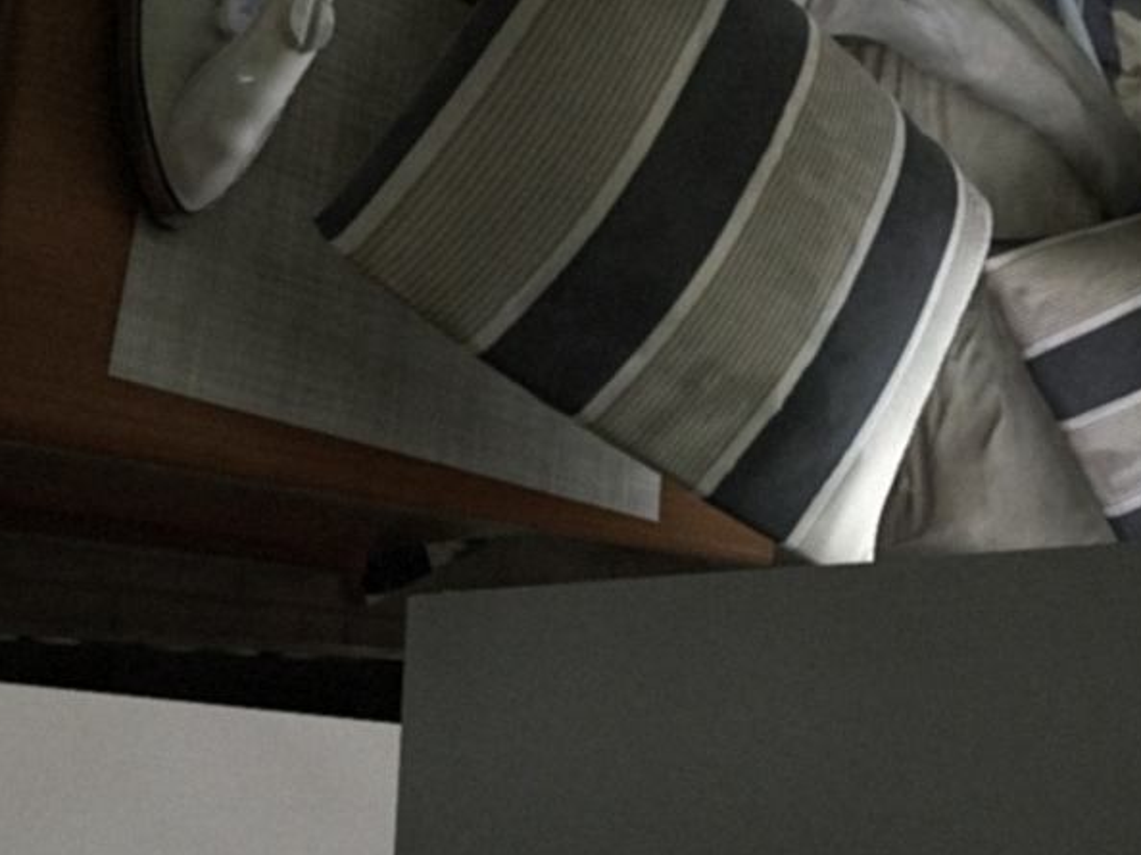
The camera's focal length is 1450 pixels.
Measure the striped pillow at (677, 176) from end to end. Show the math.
Real size ≈ 39.0 cm
Edge pixels: (458, 30), (942, 354)
Size in the image = sqrt((942 - 458)^2 + (354 - 30)^2) = 582 px
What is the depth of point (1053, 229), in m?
1.496
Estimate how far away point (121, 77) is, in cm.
81.1
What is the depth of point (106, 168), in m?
0.813
